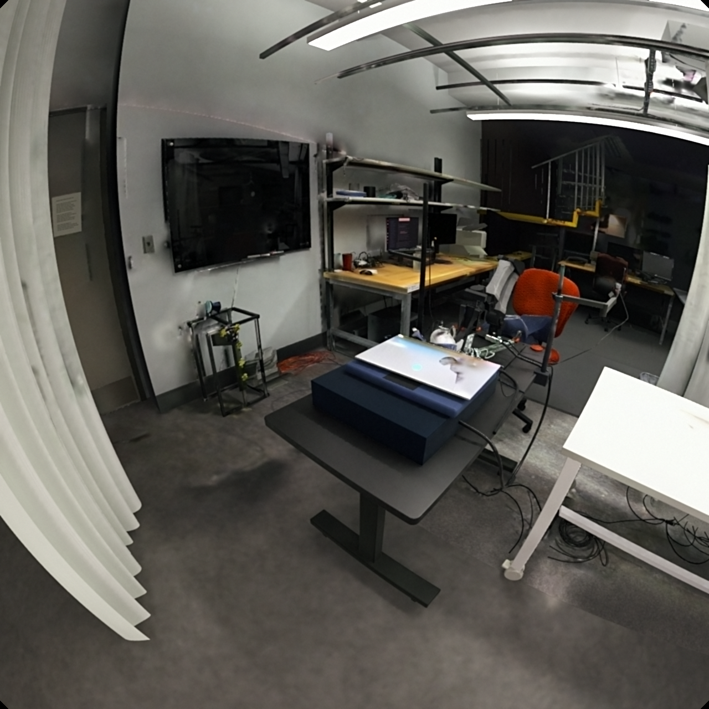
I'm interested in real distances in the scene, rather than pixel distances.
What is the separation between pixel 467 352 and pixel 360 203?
6.116 feet

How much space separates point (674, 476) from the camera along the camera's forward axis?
65.4 centimetres

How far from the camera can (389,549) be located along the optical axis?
1.338 metres

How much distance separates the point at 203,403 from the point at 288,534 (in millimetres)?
1382

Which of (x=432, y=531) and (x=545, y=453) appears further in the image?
(x=545, y=453)

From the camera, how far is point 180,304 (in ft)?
7.083

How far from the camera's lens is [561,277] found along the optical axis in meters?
1.079

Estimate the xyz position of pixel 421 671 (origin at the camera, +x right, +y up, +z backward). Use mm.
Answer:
(235, -1105, -813)

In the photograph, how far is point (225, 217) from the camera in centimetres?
217.3

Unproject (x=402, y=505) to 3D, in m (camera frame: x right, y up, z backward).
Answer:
(0.108, -0.338, -0.707)

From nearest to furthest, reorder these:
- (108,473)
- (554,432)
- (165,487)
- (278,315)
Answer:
(108,473)
(165,487)
(554,432)
(278,315)

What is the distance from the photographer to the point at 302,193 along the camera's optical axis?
2.582 m

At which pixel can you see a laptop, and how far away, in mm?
(468, 376), 959 mm

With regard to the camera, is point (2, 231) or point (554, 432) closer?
point (2, 231)

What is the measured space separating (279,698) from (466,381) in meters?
1.241

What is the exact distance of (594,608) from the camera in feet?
2.933

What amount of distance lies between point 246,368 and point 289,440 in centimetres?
187.4

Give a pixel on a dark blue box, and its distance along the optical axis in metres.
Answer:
(334, 391), 0.981 metres

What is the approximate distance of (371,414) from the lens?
893mm
